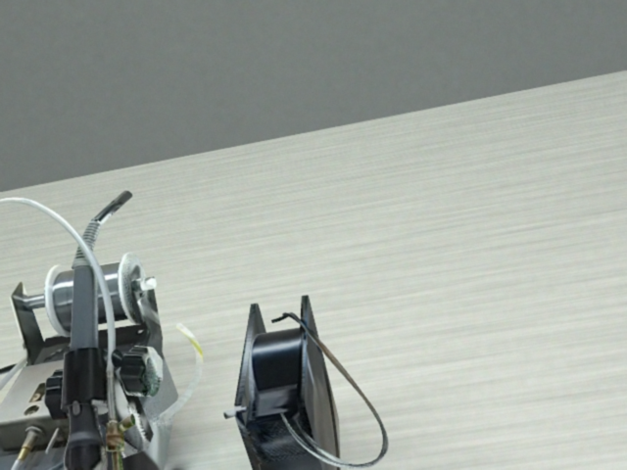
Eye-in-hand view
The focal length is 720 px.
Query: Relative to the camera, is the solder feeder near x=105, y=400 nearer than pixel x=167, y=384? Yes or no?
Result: Yes.
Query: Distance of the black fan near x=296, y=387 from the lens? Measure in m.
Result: 0.408 metres.
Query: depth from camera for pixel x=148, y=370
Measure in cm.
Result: 41.8 centimetres.
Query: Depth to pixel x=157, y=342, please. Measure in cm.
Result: 58.9 centimetres.
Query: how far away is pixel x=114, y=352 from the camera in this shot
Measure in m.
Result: 0.409 metres.
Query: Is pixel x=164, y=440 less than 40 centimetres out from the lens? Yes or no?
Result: No.
